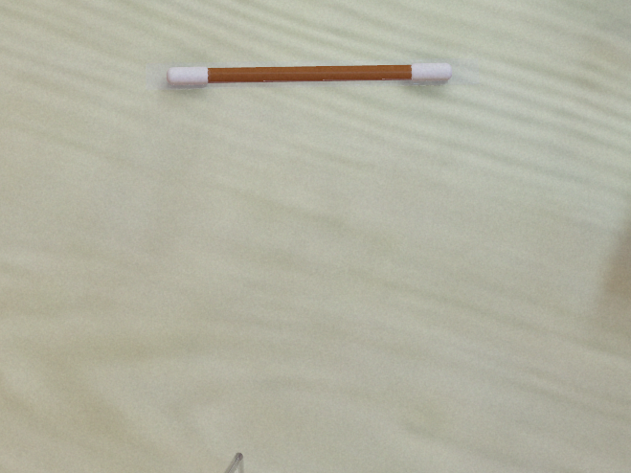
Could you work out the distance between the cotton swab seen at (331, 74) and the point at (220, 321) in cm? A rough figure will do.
8 cm.

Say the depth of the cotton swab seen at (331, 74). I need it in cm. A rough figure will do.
52 cm.

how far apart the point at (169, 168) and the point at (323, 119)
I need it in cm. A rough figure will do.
5 cm.

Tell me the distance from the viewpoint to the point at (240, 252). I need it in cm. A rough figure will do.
51 cm.

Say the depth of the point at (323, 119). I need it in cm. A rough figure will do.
52 cm.

